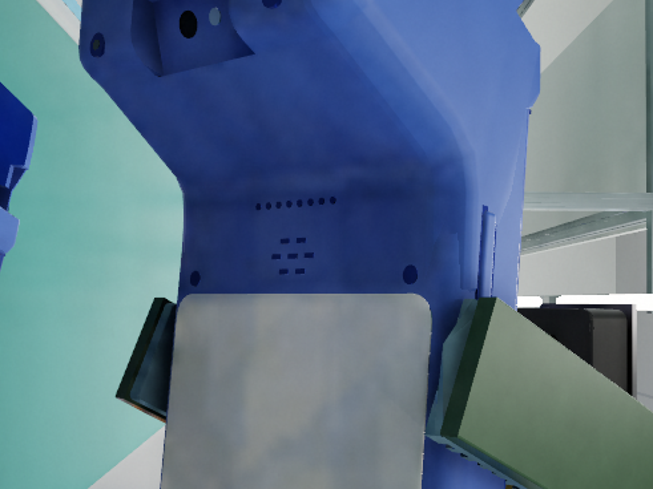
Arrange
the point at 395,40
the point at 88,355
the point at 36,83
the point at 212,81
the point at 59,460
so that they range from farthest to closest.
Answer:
1. the point at 88,355
2. the point at 59,460
3. the point at 36,83
4. the point at 212,81
5. the point at 395,40

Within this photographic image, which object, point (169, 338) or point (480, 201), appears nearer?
point (480, 201)

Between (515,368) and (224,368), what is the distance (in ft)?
0.213

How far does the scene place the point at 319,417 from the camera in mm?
199

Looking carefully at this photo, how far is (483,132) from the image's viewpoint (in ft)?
0.616

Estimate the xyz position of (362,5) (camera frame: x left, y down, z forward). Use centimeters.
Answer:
(-0.6, -3.7, 17.1)

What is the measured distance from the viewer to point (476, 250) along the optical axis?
7.30 inches

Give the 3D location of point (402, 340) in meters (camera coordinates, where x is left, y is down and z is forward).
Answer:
(-0.013, 0.016, 0.187)

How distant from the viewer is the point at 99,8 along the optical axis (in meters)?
0.211

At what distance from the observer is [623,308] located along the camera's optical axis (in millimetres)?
273

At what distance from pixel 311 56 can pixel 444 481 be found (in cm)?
7.3

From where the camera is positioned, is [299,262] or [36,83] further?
[36,83]

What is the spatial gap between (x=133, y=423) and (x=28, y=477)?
35.1cm

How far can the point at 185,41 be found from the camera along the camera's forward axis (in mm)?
200

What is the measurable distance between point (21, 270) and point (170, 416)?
383 mm

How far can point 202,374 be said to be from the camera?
8.81 inches

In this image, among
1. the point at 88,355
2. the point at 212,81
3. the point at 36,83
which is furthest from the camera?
the point at 88,355

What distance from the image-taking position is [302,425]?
0.201m

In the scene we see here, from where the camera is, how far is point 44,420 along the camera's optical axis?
2.102 ft

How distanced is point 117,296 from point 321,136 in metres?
0.701

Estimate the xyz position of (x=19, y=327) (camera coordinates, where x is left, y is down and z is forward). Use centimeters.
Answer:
(16.4, 4.4, 58.4)

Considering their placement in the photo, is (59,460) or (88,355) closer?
(59,460)

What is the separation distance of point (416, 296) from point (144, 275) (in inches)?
33.15
